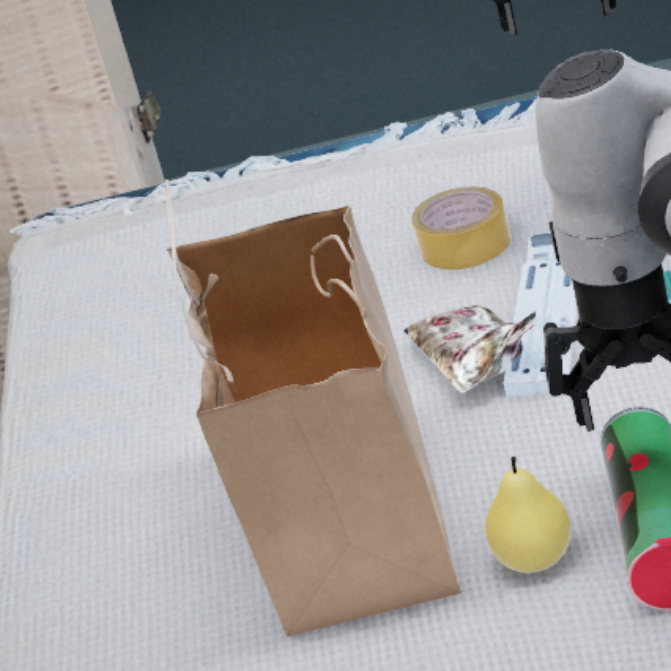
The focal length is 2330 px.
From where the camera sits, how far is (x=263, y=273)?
2172 millimetres

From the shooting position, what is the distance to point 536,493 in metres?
1.999

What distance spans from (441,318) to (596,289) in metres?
0.467

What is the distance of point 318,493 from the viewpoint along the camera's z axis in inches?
77.30

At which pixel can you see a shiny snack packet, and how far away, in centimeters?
(465, 361), 227.2 centimeters

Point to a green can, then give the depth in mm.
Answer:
(660, 555), 1920 mm

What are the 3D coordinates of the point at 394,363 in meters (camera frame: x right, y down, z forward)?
(0.053, 0.025, 2.093)

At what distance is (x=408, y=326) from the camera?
7.783 ft

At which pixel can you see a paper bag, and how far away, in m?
(328,410), 1.910 m

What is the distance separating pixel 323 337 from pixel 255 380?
7.8 centimetres

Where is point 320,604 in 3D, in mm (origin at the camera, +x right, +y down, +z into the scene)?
(-13, 233, 2021)

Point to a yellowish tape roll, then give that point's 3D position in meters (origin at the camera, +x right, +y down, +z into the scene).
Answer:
(443, 222), at (0.119, -0.124, 2.557)

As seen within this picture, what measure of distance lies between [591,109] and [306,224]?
422 mm

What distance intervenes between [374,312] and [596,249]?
0.941ft

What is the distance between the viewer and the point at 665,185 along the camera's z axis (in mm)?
1735

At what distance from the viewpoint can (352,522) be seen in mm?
1982

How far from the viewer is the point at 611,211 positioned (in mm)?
1842

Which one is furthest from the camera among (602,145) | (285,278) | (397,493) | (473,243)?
(473,243)

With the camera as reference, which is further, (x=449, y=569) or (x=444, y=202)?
(x=444, y=202)

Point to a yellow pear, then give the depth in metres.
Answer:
(517, 517), 1.996 metres

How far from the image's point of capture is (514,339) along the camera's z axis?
224.7cm

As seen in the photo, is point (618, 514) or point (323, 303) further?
point (323, 303)
